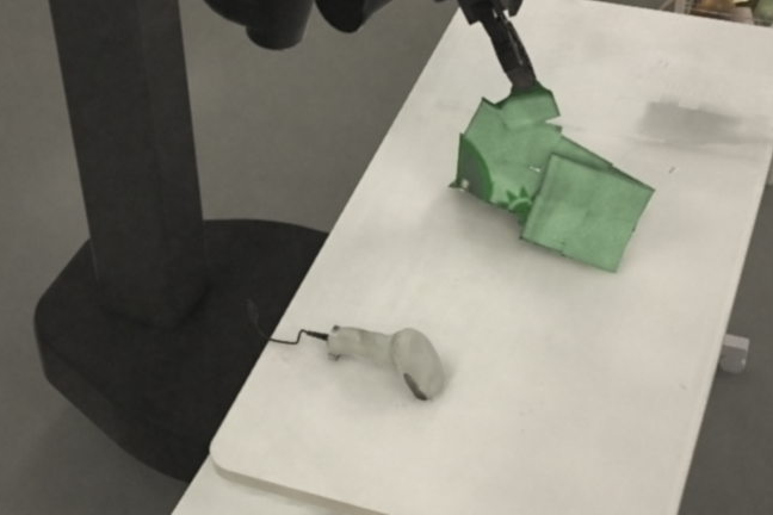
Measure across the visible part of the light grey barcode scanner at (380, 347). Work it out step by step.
Actual span ≈ 17.0 cm
Opposite edges: (332, 326), (446, 377)
Span in the image = √((446 - 332)² + (377 - 326)²) = 125 px
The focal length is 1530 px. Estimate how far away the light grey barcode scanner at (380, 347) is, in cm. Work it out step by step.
Distance from the camera = focal length · actual span / span in the image = 1530 · 17.0 / 125 = 208.1 cm
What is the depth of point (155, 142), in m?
2.555
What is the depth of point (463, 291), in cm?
222.5
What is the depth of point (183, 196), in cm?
270.9
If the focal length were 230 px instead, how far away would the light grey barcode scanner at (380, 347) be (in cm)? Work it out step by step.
Distance from the camera = focal length · actual span / span in the image = 230 · 17.0 / 125 = 31.3 cm
